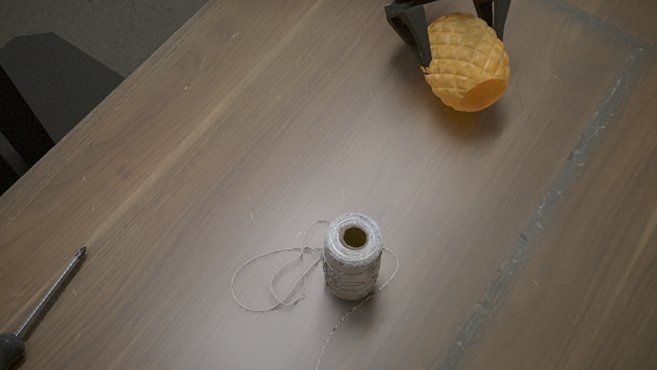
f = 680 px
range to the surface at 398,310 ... 65.1 cm
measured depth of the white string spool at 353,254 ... 56.9 cm
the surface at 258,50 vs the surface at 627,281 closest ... the surface at 627,281
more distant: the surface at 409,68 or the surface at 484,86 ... the surface at 409,68
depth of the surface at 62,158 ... 72.6 cm
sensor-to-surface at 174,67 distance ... 78.2 cm
